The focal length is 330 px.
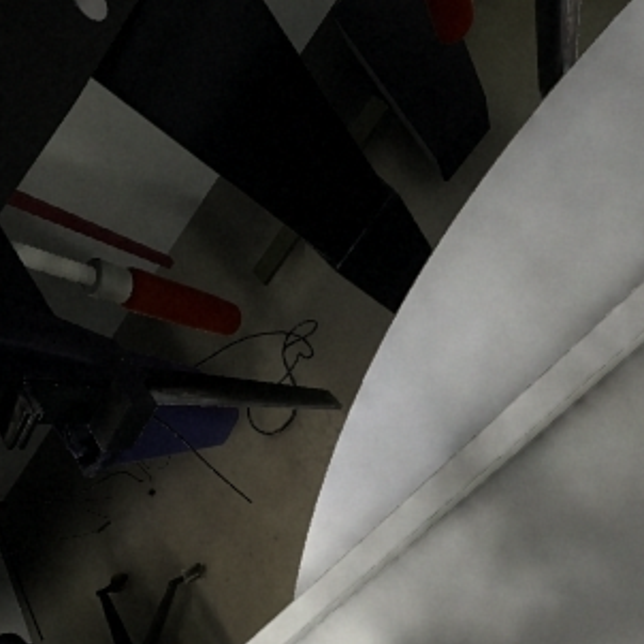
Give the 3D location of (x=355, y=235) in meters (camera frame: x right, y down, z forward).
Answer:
(0.034, -0.057, 0.289)

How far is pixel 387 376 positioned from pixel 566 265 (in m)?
0.088

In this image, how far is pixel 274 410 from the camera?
3.771ft

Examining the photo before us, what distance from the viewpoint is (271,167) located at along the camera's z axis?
227 mm

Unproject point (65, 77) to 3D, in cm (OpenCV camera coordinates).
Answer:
(-8.0, -7.4, 16.9)

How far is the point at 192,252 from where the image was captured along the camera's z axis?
1.566 meters

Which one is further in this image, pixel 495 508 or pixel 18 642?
pixel 18 642

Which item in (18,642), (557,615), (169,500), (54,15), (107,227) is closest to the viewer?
(557,615)

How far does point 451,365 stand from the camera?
136 mm

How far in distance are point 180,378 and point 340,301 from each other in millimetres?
954

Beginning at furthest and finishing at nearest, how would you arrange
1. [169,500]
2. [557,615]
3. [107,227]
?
1. [107,227]
2. [169,500]
3. [557,615]

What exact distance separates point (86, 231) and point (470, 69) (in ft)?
4.091

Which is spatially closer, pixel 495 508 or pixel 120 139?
pixel 495 508

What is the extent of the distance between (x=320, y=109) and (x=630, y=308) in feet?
0.630

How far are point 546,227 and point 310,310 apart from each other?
1038mm

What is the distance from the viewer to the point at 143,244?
1.596m

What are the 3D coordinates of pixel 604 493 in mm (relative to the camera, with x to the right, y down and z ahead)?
(101, 61, 85)

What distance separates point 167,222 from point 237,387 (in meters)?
1.526

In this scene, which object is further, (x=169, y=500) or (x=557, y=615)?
(x=169, y=500)

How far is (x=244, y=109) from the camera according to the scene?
0.672 ft

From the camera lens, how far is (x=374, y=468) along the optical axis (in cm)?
14.4

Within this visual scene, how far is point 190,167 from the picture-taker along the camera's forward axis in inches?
59.40

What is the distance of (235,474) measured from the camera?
118.1cm
